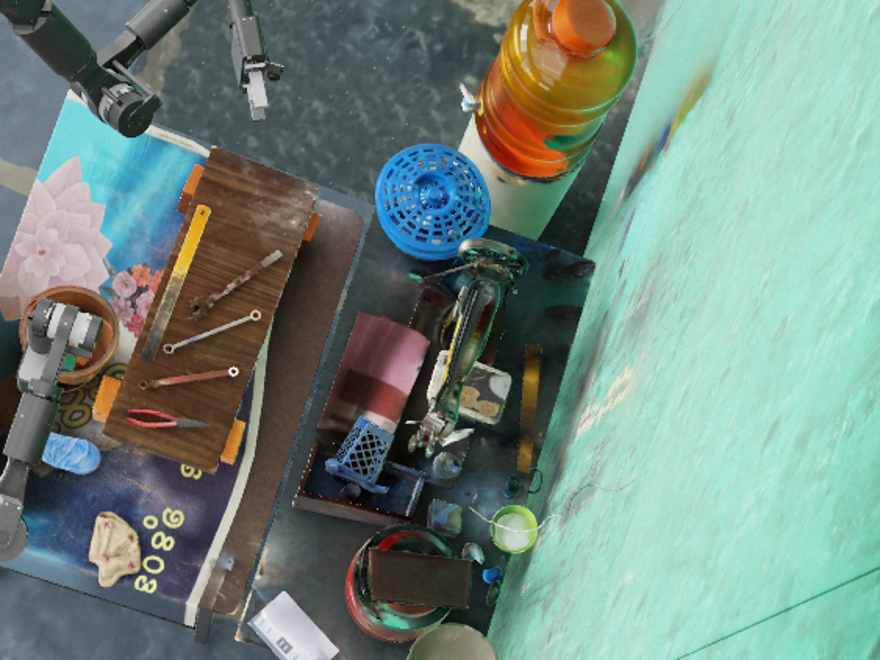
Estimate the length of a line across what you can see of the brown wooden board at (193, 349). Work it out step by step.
True size ≈ 59.1 cm
Opposite edges: (156, 454), (259, 163)
Apparent size = √((259 - 156)² + (454 - 163)²) = 309 px
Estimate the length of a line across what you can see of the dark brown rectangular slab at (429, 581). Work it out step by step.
True size ≈ 17.9 cm
Opposite edges: (370, 574), (471, 586)
Apparent size = √((471 - 370)² + (586 - 574)²) = 102 px
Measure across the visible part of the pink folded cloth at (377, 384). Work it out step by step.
True size ≈ 14.5 cm
Opposite edges: (337, 370), (407, 396)
Apparent size = √((407 - 337)² + (396 - 370)²) = 75 px
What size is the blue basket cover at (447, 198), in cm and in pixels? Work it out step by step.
True size ≈ 22.0 cm
Opposite edges: (375, 198), (489, 198)
Apparent size = 489 - 375 = 114 px
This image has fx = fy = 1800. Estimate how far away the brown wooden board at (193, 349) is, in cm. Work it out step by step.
Distance = focal length · true size / apparent size = 1800 · 59.1 / 309 = 344.3 cm
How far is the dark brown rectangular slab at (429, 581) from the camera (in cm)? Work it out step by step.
Distance = focal length · true size / apparent size = 1800 · 17.9 / 102 = 315.9 cm
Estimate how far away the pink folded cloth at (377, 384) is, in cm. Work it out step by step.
Distance = focal length · true size / apparent size = 1800 · 14.5 / 75 = 348.0 cm
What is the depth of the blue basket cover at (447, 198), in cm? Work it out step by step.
Distance = focal length · true size / apparent size = 1800 · 22.0 / 114 = 347.4 cm
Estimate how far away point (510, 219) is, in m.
4.153
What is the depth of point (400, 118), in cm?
443.2
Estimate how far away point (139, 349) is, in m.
3.271
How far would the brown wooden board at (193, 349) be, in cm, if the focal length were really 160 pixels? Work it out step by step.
Distance = focal length · true size / apparent size = 160 · 59.1 / 309 = 30.6 cm
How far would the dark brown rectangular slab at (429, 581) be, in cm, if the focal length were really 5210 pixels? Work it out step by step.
Distance = focal length · true size / apparent size = 5210 · 17.9 / 102 = 914.3 cm
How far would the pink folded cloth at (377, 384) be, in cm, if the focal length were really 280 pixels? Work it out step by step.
Distance = focal length · true size / apparent size = 280 · 14.5 / 75 = 54.1 cm
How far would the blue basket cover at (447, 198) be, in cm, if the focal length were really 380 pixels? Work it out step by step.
Distance = focal length · true size / apparent size = 380 · 22.0 / 114 = 73.3 cm
